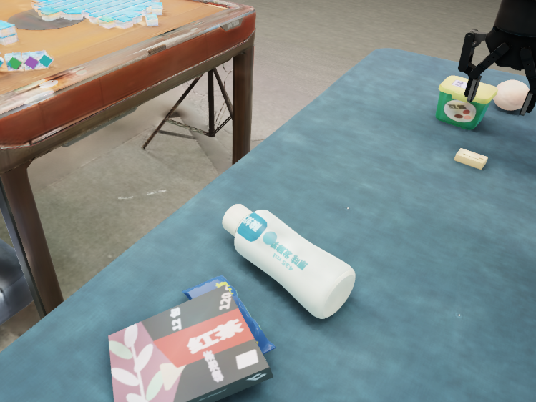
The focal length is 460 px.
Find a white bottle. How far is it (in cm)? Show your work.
Pixel: (255, 232)
Edge pixels: (237, 227), (345, 300)
Size in the image = √((345 - 237)² + (300 - 227)²) = 130 px
True size ≈ 14.5 cm
Depth = focal length · true size / size in the image = 460 · 14.5 / 130 = 51.3 cm
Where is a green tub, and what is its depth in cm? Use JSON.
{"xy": [456, 116], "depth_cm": 84.0}
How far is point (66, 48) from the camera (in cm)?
118.5
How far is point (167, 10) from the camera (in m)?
1.479
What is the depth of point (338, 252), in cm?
58.0
